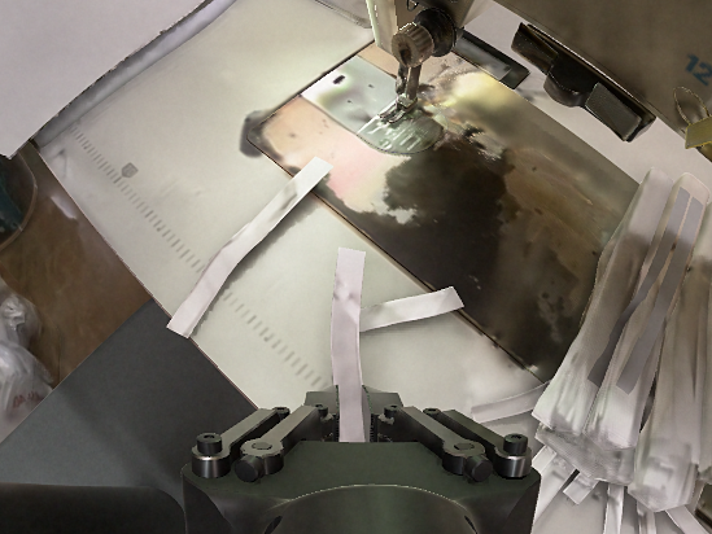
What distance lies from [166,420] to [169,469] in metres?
0.08

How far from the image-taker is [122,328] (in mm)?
749

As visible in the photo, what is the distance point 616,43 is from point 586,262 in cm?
17.8

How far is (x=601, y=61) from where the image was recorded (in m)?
0.16

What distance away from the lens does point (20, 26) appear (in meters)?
0.35

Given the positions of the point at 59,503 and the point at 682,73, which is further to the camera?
the point at 59,503

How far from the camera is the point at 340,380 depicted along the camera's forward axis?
0.740ft

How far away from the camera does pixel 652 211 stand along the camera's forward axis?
11.14 inches

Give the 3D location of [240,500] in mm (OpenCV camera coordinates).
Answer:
(-26, 54, 101)

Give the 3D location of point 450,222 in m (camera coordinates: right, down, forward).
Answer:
(0.060, -0.028, 0.303)

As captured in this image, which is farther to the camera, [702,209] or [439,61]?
[439,61]

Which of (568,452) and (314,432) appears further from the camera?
(568,452)

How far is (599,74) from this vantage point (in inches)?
6.46

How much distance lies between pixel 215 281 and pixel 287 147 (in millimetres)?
107

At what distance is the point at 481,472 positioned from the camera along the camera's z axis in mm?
111

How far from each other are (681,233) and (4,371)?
3.500ft

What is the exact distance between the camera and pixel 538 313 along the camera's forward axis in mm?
281
